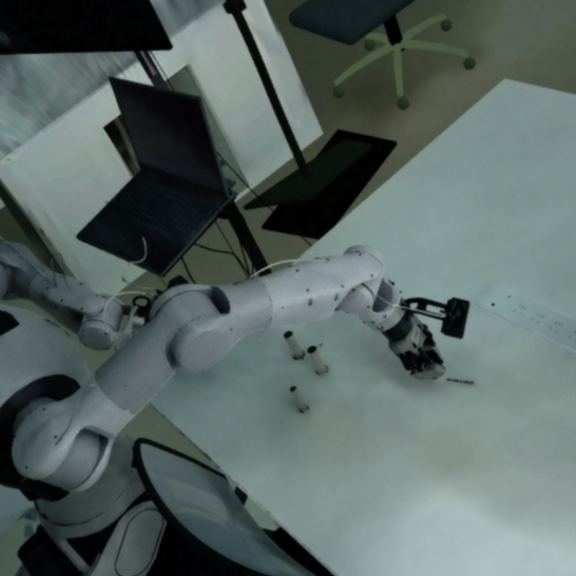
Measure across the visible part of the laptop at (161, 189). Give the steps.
Actual span ≈ 39.1 cm
Edges: (145, 269), (182, 92)
Span in the image = √((182 - 145)² + (269 - 92)²) = 181 px
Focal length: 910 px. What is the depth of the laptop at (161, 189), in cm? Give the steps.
Depth = focal length · actual span / span in the image = 910 · 39.1 / 181 = 196.6 cm
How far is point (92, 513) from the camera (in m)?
1.747
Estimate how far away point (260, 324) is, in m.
1.422
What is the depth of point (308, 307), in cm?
144.7
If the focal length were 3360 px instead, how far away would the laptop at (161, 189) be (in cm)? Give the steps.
Depth = focal length · actual span / span in the image = 3360 · 39.1 / 181 = 725.8 cm
